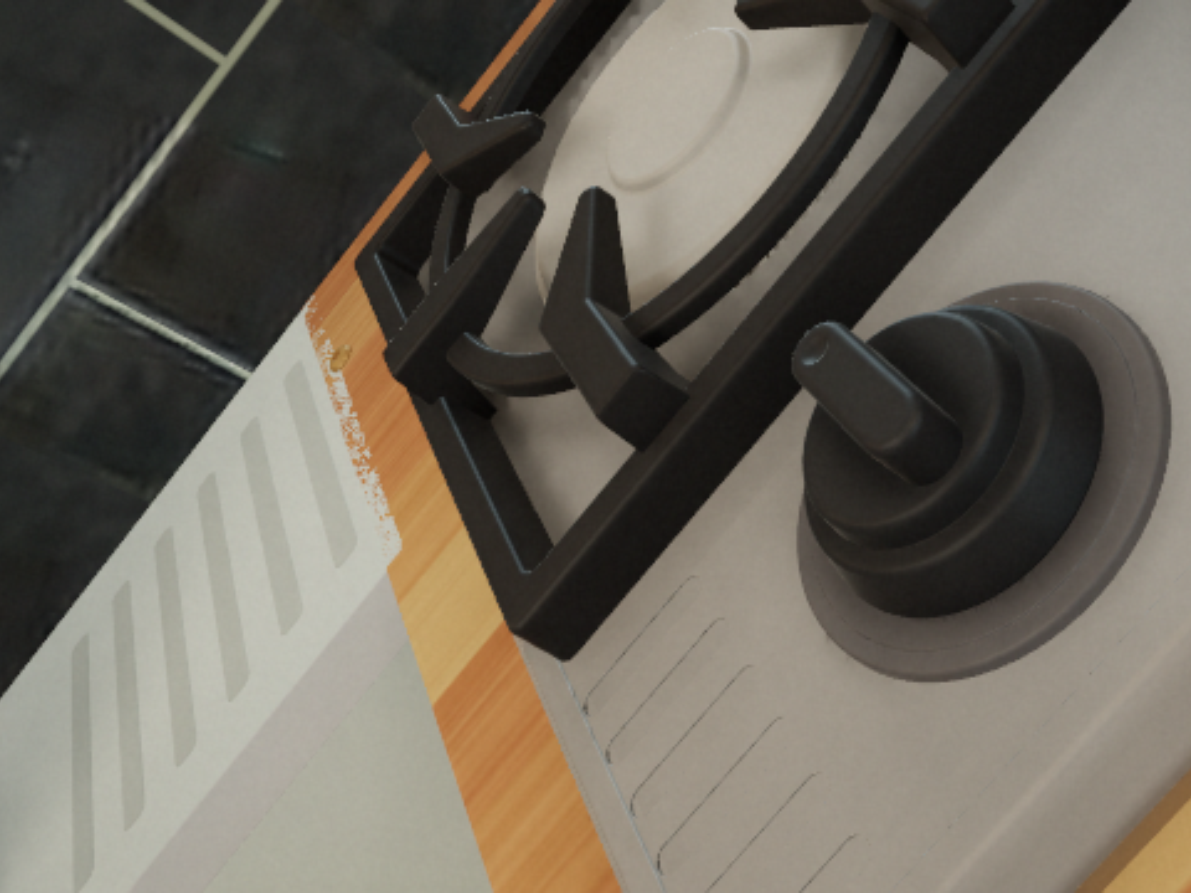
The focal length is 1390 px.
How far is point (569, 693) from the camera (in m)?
0.185
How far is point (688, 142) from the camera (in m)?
0.216
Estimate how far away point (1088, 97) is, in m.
0.171
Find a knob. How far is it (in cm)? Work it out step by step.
Pixel: (954, 462)
Endpoints: (940, 310), (967, 610)
Size in pixels = √((967 − 940)² + (610 − 310)²) = 301 px
True size ≈ 3.2 cm
Distance = focal length × true size / size in pixels = 1390 × 3.2 / 301 = 14.8 cm
